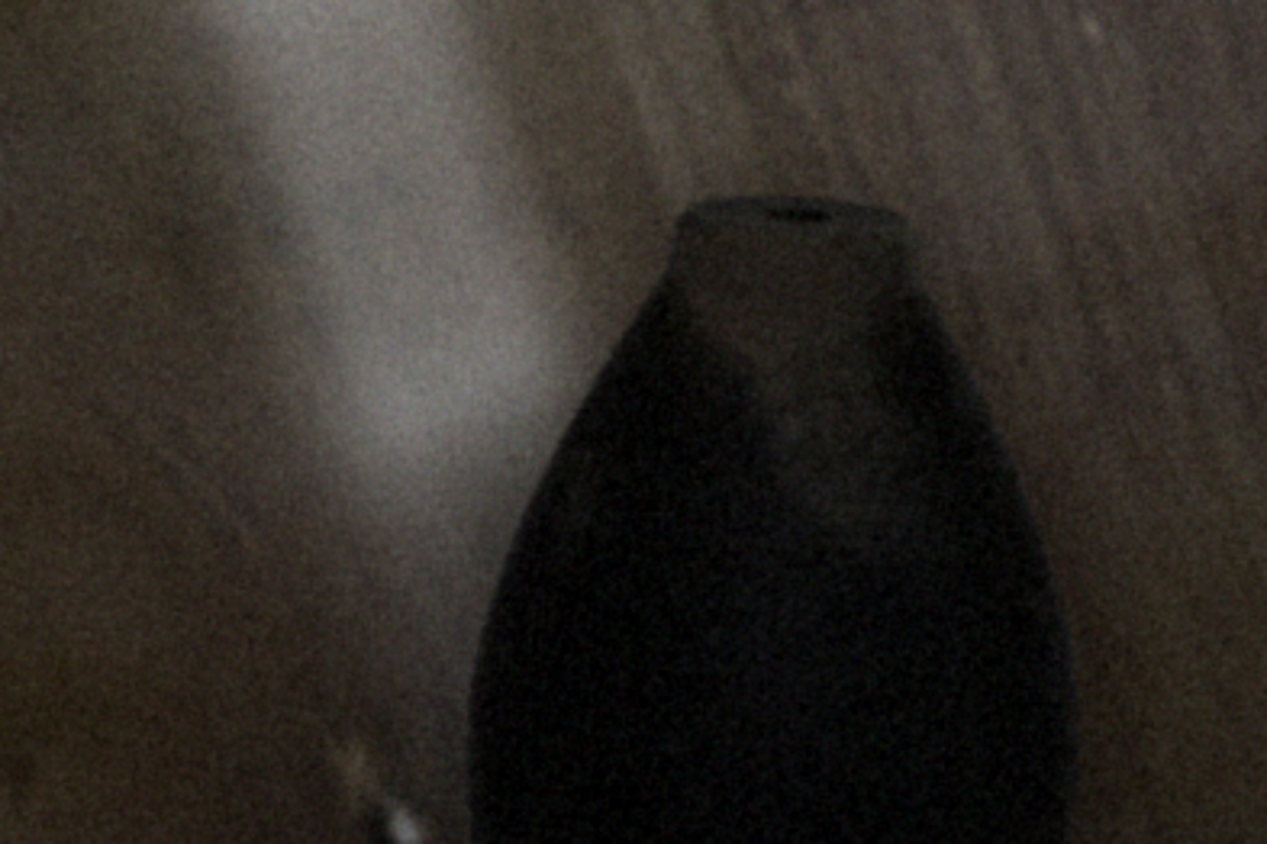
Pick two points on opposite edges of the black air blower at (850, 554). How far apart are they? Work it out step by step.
True span ≈ 4.5 cm
Opposite edges: (506, 554), (1047, 554)
Span in the image = 1047 - 506 = 541 px
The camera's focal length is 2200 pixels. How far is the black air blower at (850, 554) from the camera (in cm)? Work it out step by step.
Depth = focal length * true span / span in the image = 2200 * 4.5 / 541 = 18.3 cm
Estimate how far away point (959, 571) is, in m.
0.18
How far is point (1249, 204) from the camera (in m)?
0.23
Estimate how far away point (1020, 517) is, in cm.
18.7
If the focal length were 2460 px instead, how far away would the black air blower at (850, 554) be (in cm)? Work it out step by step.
Depth = focal length * true span / span in the image = 2460 * 4.5 / 541 = 20.5 cm
